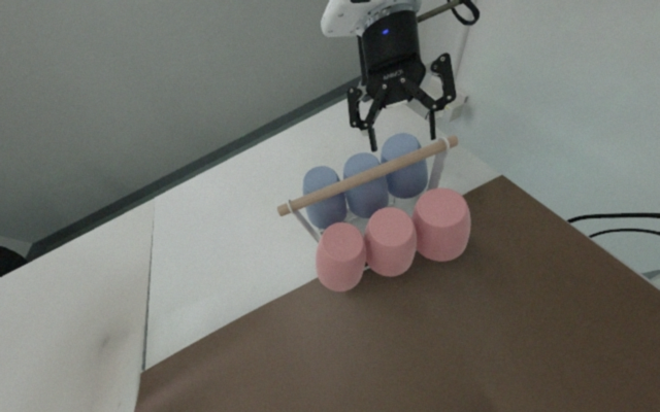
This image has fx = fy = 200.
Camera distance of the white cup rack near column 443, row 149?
10.2 in
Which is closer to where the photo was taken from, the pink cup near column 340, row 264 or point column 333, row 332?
the pink cup near column 340, row 264
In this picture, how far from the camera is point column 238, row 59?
58.3 in
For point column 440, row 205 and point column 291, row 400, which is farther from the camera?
point column 291, row 400
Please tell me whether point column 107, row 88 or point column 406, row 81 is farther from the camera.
point column 107, row 88
